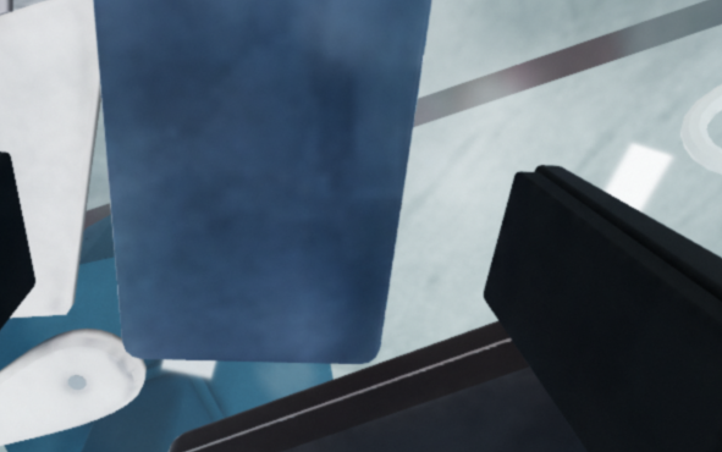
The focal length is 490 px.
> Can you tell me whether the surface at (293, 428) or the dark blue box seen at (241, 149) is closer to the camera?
dark blue box seen at (241, 149)
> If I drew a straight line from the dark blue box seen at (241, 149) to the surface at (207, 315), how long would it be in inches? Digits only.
1.6
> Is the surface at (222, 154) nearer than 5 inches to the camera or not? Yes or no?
yes
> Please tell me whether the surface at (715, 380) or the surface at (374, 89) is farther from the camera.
surface at (374, 89)
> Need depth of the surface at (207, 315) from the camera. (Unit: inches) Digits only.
4.4
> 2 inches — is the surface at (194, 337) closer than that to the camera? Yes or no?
no
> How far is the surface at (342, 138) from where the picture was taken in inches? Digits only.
4.0
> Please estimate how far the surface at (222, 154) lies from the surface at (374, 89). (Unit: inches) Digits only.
1.3
